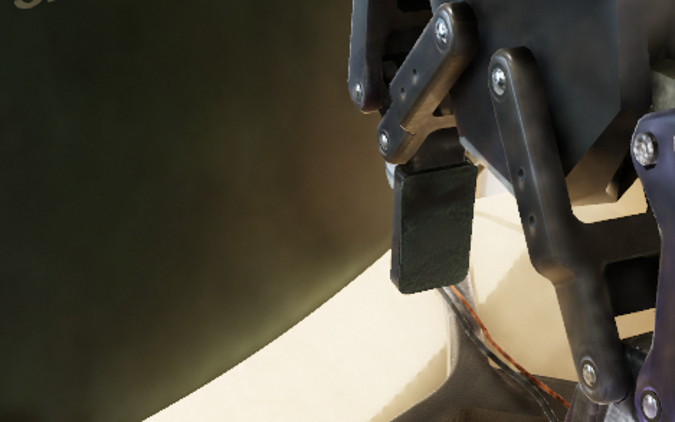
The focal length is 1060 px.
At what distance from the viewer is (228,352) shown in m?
0.52

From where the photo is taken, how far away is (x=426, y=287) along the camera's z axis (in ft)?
0.96

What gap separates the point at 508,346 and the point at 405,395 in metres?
0.09

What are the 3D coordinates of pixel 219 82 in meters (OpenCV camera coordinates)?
(-0.047, -0.051, 0.434)

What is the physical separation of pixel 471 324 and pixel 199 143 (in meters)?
0.36

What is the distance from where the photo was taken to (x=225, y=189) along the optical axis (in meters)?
0.46

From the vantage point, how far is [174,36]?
40.6 centimetres

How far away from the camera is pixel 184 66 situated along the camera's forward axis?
0.42 meters

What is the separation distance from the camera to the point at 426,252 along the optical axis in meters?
0.29

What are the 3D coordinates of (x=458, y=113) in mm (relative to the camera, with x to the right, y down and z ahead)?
(27, -21, 234)

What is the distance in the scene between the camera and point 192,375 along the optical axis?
0.51 metres

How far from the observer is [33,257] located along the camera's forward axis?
404mm

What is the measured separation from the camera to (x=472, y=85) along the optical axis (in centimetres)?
22.4

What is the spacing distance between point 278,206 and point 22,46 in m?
0.17

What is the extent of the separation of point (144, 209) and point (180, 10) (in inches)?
3.17

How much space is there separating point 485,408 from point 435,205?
40.2 cm

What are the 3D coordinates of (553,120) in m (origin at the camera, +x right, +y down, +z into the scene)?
(0.040, -0.017, 0.195)
